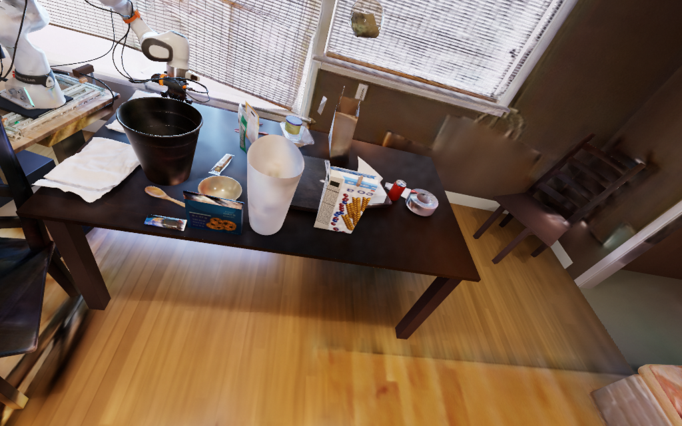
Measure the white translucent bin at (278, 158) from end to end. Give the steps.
True size ≈ 37.7 cm
Edge pixels: (275, 134), (275, 232)
Size in the image = 232 − 134 = 98 px
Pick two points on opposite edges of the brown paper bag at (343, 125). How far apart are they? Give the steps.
True size ≈ 34.8 cm
Edge pixels: (336, 159), (349, 97)
Size in the image = √((349 − 336)² + (159 − 97)²) = 63 px
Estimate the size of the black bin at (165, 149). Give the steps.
True size ≈ 31.2 cm
Edge pixels: (145, 173), (164, 97)
Size in the image = √((164 − 145)² + (173 − 97)²) = 78 px
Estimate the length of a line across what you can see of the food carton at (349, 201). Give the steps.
True size ≈ 18.2 cm
Edge pixels: (321, 195), (366, 206)
Size in the image = √((366 − 321)² + (206 − 195)²) = 46 px
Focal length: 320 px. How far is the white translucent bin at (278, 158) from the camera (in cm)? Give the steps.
Depth = focal length × true size ÷ size in the image = 320 × 37.7 ÷ 98 = 123.1 cm
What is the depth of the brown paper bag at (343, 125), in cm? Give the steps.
Depth = focal length × true size ÷ size in the image = 320 × 34.8 ÷ 63 = 176.8 cm
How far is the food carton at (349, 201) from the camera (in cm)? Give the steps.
Depth = focal length × true size ÷ size in the image = 320 × 18.2 ÷ 46 = 126.6 cm
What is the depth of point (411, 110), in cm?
246.0
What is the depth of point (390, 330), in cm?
196.9
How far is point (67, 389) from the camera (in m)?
1.355
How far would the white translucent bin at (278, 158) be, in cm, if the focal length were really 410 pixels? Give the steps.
Depth = focal length × true size ÷ size in the image = 410 × 37.7 ÷ 98 = 157.7 cm
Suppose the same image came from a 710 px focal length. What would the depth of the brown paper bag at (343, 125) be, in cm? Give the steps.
Depth = focal length × true size ÷ size in the image = 710 × 34.8 ÷ 63 = 392.2 cm
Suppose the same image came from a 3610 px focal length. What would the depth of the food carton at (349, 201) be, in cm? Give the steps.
Depth = focal length × true size ÷ size in the image = 3610 × 18.2 ÷ 46 = 1428.3 cm
